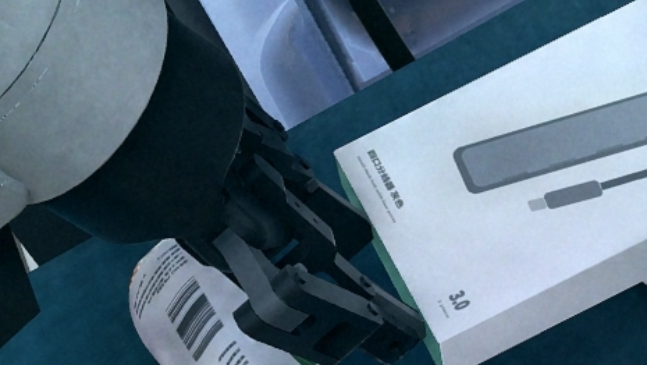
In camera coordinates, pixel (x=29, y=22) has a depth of 66.8 centimetres.
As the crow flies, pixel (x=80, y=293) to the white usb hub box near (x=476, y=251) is 28.2 centimetres.
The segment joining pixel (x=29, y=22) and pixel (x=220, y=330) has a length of 29.4 centimetres.
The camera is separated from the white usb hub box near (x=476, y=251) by 83.1 centimetres.
